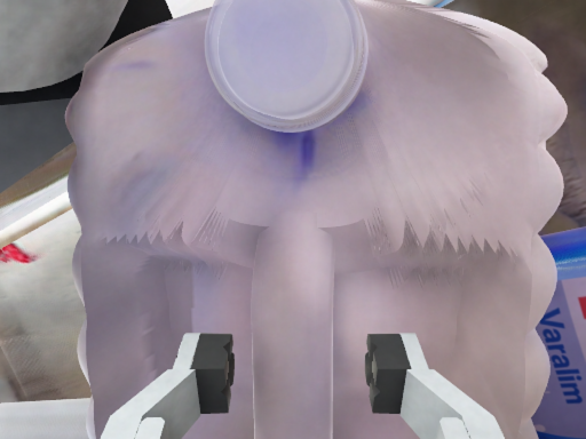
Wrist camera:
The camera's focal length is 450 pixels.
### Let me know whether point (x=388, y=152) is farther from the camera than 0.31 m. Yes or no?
no

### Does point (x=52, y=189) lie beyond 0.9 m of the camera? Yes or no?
no

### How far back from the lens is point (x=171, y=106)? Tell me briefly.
Depth: 0.162 m.

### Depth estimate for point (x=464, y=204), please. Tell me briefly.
0.134 m.

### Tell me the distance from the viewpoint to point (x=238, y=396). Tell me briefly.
Roughly 0.191 m from the viewpoint.

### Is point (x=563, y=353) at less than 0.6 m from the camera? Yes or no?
yes

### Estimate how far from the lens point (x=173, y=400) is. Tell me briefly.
Close to 0.118 m.

